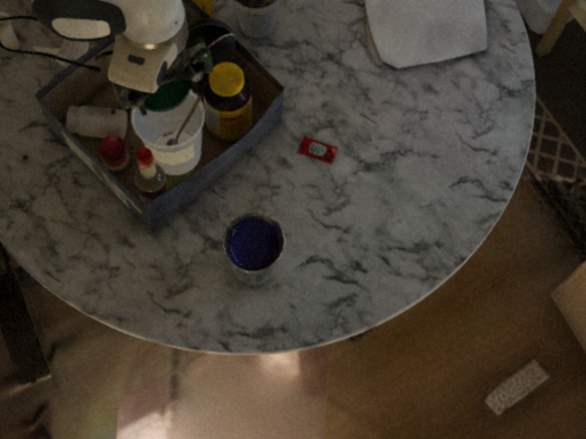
Which is nearer to the camera, would you say: pixel column 484, row 399 or the clear plastic cup at column 258, row 22?
the clear plastic cup at column 258, row 22

what is distance of the white paper at column 432, row 14 to the camera
Report lengths in centimeters.
174 cm

Measure how much further back pixel column 465, row 0 is relative to pixel column 132, row 204. Report lengths in centimeters.
23 cm

Find the real distance, not the image one, between pixel column 484, row 399 and the white paper at column 432, row 14. Report lengths in centimeters.
98 cm

Which is at a greater distance from the camera, pixel column 10, row 339 or pixel column 15, row 198?
pixel column 10, row 339

